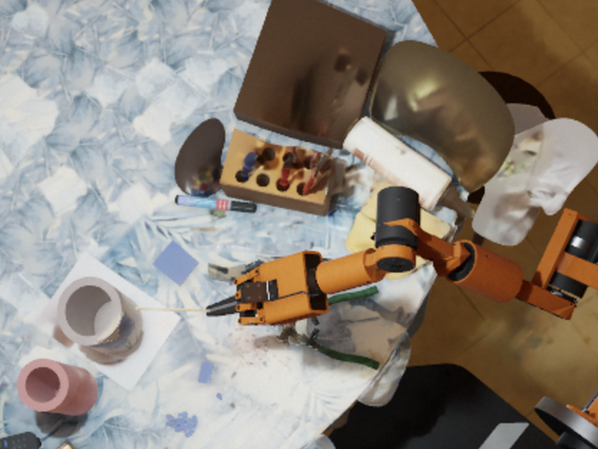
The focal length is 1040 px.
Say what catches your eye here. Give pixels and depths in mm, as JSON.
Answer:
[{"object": "whitish plastic bag", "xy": [558, 155], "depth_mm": 1864}, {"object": "grey hollow cylinder", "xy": [111, 312], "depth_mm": 1753}, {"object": "white bottle", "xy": [360, 144], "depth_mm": 1731}, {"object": "dark brown box", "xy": [316, 46], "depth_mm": 1769}]

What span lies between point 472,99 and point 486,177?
0.134 metres

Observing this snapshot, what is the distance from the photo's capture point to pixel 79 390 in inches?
64.31

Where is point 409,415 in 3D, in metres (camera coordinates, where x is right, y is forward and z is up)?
(0.214, 2.024, -0.369)

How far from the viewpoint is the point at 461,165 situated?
1.736 m

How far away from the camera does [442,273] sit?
1.346m

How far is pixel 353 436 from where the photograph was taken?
2025 mm

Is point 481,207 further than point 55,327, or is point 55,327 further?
point 481,207

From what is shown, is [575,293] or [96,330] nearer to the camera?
[575,293]

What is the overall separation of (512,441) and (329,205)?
79.9cm

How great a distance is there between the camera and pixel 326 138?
5.706 feet

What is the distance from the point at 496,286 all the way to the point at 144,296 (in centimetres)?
65.3

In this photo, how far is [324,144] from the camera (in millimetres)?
1775

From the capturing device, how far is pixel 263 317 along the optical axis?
4.629ft

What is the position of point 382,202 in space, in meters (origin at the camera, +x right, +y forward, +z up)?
(0.104, 1.301, 0.027)

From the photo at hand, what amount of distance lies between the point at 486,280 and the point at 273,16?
2.206ft

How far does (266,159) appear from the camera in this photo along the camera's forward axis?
5.796 ft

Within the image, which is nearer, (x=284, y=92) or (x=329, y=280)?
(x=329, y=280)
